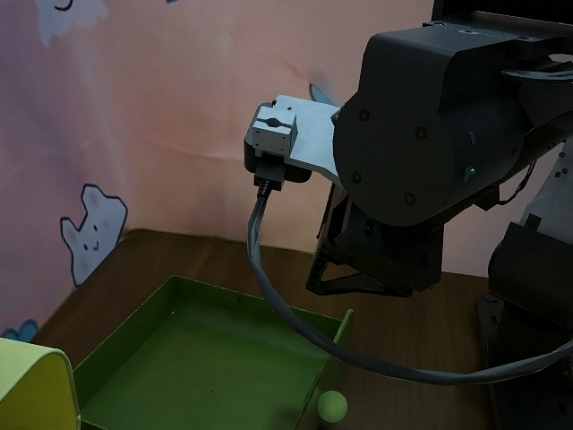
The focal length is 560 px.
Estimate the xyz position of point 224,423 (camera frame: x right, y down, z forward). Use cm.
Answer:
(-5.2, 17.5, 46.7)

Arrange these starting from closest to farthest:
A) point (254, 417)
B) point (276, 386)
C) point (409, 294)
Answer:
point (409, 294) < point (254, 417) < point (276, 386)

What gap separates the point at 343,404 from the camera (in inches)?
17.43

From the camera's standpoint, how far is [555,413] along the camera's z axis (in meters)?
0.47

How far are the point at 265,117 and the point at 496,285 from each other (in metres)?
0.27

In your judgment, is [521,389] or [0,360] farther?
[521,389]

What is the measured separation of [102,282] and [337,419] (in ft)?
1.08

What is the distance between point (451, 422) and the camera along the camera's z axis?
0.48 m

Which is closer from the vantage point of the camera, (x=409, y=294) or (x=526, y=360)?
(x=526, y=360)

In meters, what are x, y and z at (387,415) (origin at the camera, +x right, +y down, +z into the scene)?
(0.088, 0.174, 0.484)

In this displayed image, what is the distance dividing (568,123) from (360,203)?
10.8 cm

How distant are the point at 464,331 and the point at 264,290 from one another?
1.287 feet

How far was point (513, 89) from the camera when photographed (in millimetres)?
231

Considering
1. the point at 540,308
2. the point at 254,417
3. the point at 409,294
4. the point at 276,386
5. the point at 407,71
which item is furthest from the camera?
the point at 276,386

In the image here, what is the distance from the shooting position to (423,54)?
0.20m

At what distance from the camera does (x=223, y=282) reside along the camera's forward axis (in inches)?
25.52

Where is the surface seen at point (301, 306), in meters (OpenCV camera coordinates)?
(0.016, 0.101, 0.614)

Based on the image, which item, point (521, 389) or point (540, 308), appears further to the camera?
point (521, 389)

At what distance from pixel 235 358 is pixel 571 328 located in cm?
29.6

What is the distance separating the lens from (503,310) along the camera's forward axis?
0.50m

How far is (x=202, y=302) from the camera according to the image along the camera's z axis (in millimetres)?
587

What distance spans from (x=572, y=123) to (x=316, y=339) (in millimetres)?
154

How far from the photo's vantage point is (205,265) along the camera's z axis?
0.68m
